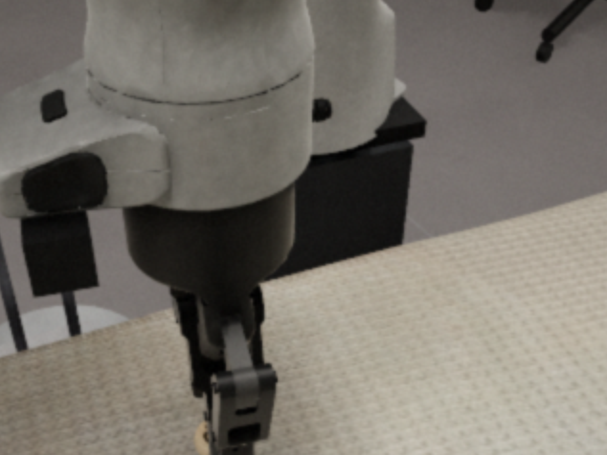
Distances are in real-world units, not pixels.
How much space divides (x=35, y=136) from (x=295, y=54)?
0.329 ft

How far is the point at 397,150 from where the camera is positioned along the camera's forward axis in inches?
28.14

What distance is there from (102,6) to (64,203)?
74 millimetres

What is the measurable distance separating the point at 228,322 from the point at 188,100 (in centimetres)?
11.2

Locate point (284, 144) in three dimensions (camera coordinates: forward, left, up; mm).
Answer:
(321, 7, 31)

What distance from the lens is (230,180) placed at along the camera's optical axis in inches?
12.37

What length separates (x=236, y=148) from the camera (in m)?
0.31

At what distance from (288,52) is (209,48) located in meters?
0.03

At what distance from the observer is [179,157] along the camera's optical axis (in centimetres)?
30.6

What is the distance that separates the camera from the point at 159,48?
285 mm

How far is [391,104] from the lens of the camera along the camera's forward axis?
741 millimetres

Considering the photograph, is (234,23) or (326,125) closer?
(234,23)

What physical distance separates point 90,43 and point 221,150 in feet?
0.20

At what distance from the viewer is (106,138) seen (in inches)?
11.79

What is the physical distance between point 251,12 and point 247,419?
0.18 metres

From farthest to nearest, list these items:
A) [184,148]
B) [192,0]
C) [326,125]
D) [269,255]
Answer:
[326,125] > [269,255] > [184,148] > [192,0]

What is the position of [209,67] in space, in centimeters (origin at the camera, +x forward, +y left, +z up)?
(28.8, 3.2, 5.4)

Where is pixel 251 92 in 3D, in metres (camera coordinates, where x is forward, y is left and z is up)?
(0.297, 0.018, 0.047)

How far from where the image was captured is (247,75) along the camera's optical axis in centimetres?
29.3

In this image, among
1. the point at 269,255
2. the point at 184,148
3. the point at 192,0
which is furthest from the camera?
the point at 269,255

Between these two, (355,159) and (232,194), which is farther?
(355,159)

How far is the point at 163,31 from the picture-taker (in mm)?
281
